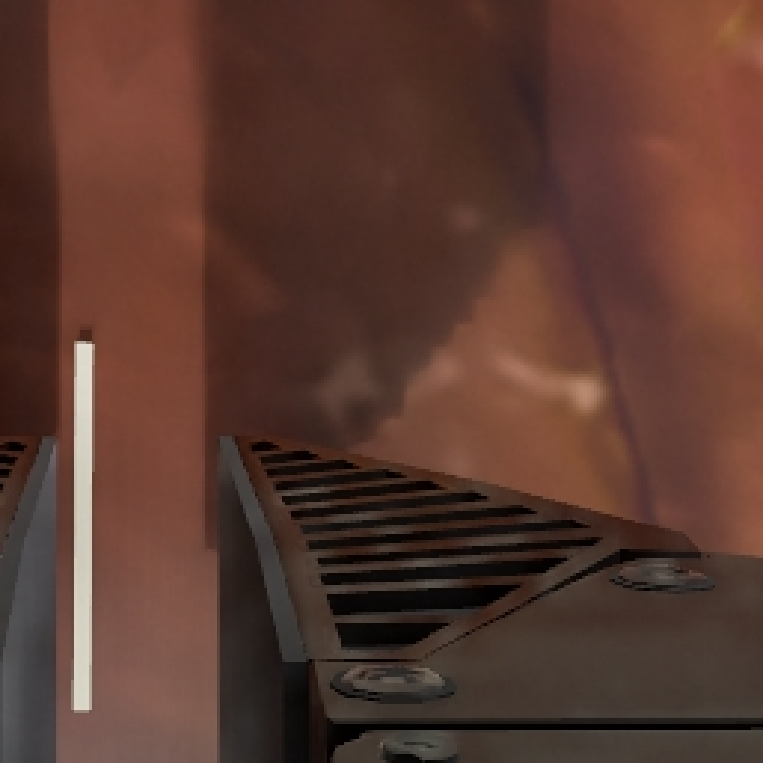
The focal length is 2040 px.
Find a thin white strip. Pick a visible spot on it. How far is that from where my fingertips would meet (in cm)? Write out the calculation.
Where the fingertips would meet: pixel (137, 616), depth ≈ 15.6 cm
Thin white strip: pixel (78, 390), depth ≈ 17.7 cm
Ahead = object depth − fingertip depth = 17.7 − 15.6 = 2.1 cm
Right of the fingertips ≈ -0.5 cm
Down from the fingertips ≈ -1.5 cm
Distance = √(ahead² + right² + down²) = √(2.1² + (-0.5)² + (-1.5)²) = 2.6 cm
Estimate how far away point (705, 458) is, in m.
0.18
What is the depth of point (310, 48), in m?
0.18
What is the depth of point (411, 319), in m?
0.18
